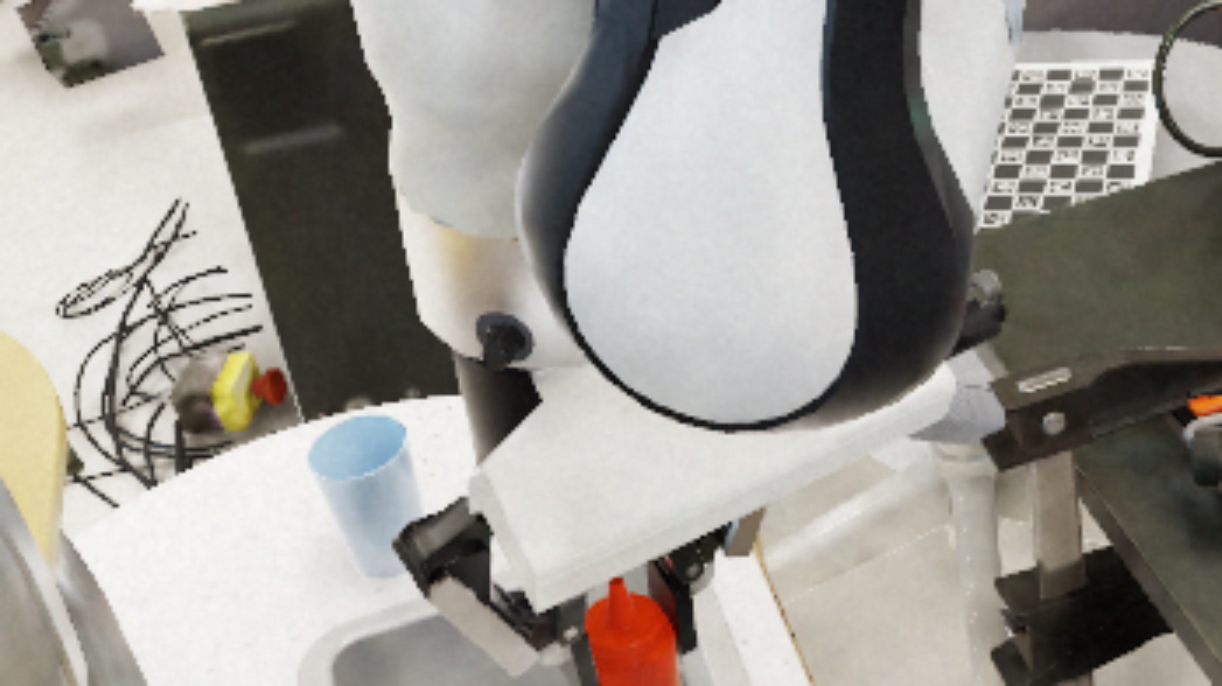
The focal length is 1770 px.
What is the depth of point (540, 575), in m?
0.445
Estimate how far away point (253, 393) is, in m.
1.924
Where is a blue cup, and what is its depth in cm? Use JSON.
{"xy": [383, 474], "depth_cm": 80.6}
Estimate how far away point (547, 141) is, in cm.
36.4
